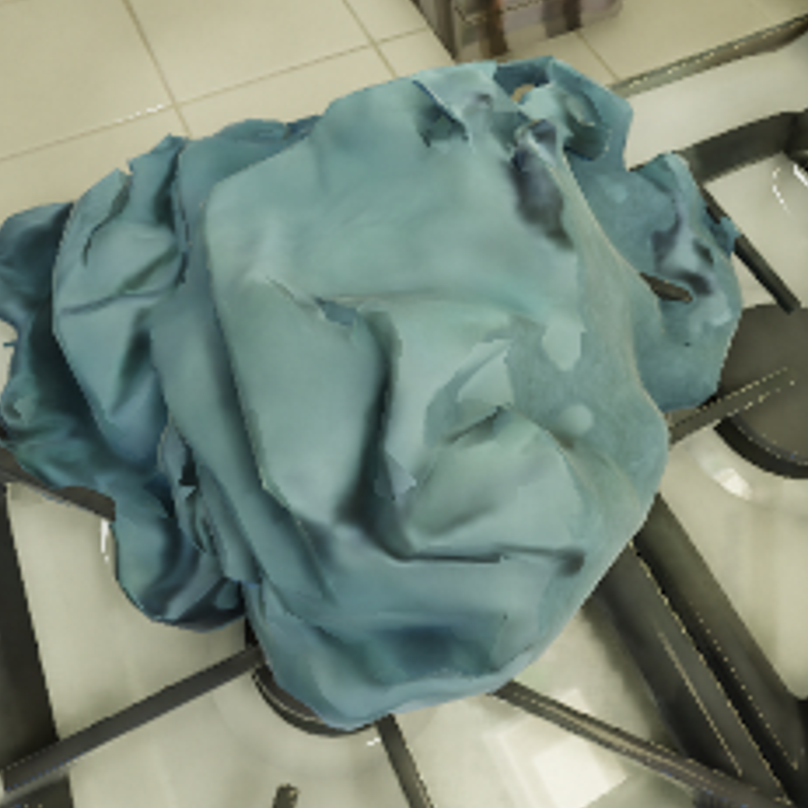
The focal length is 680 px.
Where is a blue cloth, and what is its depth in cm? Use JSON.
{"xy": [348, 334], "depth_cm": 19.3}
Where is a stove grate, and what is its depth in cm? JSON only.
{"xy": [29, 743], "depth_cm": 21.9}
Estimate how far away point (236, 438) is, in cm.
20.3
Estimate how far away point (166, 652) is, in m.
0.26
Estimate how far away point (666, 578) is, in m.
0.26
